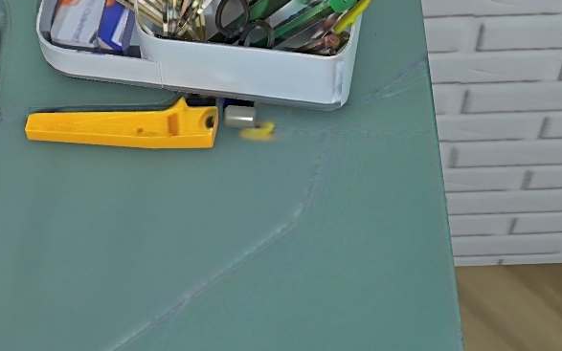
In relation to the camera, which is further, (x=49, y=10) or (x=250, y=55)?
(x=49, y=10)

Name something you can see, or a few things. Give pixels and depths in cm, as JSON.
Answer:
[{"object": "green marker", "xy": [301, 23], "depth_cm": 109.2}, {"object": "yellow utility knife", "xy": [190, 133], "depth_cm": 112.3}, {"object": "dark green cylinder", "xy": [266, 10], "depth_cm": 108.8}]

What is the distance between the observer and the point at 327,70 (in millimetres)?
1087

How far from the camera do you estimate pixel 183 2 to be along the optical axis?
1080 millimetres

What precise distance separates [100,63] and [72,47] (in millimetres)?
28

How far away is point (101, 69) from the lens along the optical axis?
1.136 meters

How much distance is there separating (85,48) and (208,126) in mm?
113

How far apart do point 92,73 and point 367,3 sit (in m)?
0.232

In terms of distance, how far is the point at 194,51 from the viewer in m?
1.091

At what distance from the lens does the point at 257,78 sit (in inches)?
43.83

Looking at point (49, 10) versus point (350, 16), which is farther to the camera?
point (49, 10)

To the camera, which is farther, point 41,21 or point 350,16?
point 41,21

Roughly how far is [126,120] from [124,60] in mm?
46

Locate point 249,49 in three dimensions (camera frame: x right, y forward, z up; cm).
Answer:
(-2.3, 107.8, 9.2)

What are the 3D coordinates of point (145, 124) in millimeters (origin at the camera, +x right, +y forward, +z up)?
(-103, 1129, 39)

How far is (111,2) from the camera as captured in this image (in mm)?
1140

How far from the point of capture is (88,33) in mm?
1132

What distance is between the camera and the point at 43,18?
114.5 centimetres
